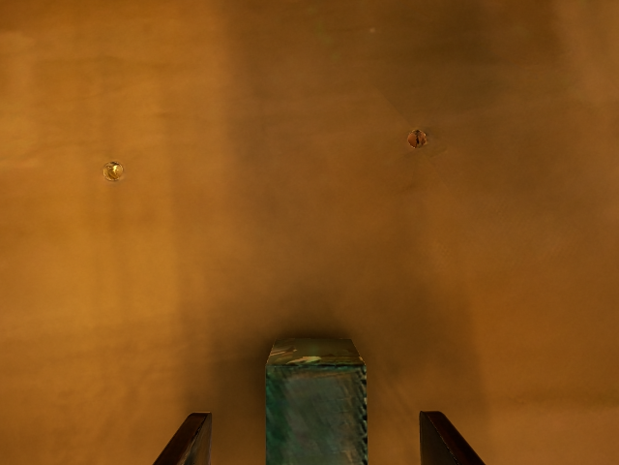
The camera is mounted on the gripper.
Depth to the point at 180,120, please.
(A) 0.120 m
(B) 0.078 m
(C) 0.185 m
(A)
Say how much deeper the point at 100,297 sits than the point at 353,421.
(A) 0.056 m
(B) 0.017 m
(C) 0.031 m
(C)
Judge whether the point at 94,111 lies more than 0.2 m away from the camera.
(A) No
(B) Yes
(A)
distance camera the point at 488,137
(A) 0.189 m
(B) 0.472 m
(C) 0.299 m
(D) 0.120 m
(D)
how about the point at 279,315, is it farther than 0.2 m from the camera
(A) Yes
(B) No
(B)
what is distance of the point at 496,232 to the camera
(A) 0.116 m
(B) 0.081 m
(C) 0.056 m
(A)
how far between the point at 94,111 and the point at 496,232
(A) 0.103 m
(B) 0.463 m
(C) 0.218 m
(C)
